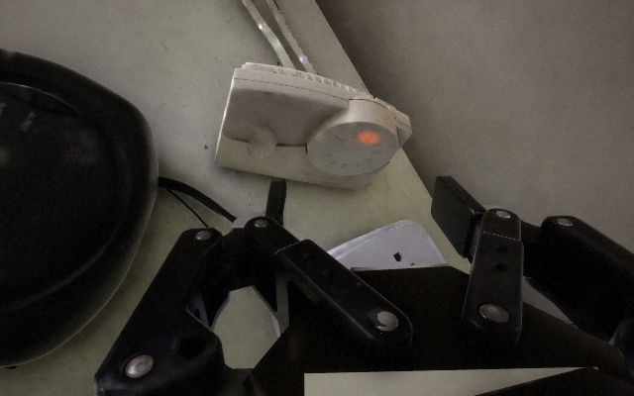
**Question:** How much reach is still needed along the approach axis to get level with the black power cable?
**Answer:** Roughly 20 millimetres.

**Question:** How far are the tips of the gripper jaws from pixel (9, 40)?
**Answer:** Roughly 218 millimetres.

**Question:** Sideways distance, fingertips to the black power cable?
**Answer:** Left: 97 millimetres.

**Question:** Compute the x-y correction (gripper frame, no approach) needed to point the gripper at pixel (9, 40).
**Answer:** Left: 195 millimetres; up: 65 millimetres.

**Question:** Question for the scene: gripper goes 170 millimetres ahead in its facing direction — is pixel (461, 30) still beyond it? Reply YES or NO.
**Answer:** NO.

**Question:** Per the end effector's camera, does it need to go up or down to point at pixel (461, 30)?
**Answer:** Up.

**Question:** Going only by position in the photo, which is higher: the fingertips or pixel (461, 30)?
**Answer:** Pixel (461, 30).

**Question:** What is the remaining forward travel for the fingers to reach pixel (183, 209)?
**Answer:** Roughly 31 millimetres.

